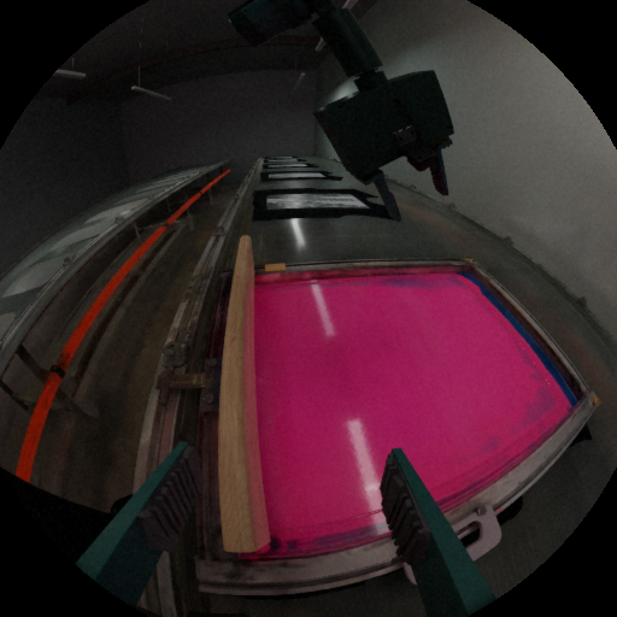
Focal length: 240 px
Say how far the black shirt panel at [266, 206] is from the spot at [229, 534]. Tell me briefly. Approximately 113.6 centimetres.
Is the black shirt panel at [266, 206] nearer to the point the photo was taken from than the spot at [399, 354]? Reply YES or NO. NO
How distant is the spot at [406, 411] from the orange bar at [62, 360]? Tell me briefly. The distance is about 119.0 centimetres.
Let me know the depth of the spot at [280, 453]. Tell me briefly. Its depth is about 24.8 centimetres.
